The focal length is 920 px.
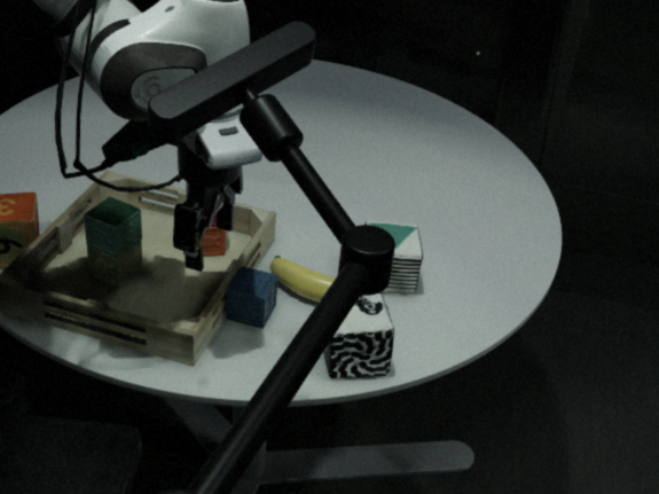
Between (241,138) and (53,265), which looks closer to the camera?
(241,138)

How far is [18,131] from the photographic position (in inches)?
62.91

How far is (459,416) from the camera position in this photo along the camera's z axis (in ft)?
7.038

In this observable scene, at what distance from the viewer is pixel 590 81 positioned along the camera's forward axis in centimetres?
222.2

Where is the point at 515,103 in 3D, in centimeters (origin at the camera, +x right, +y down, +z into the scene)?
(47.0, -36.3, 232.2)

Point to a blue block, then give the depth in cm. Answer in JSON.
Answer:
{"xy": [251, 292], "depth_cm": 121.2}

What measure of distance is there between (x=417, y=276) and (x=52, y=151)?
67.4cm

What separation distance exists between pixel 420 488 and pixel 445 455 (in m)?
0.107

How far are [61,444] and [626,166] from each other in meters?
1.730

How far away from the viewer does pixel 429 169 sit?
1.614 m

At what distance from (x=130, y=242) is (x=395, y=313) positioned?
1.246 feet

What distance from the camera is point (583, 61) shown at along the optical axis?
2.196m

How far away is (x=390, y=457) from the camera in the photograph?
2013mm

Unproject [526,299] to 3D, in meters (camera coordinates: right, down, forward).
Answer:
(0.288, 0.077, 1.339)

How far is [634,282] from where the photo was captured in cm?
262.3

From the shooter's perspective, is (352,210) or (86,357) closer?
(86,357)

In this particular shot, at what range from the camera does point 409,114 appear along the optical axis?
1.774 metres

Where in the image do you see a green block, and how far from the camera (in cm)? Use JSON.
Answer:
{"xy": [106, 234], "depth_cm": 123.0}

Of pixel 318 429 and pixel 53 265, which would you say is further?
pixel 318 429
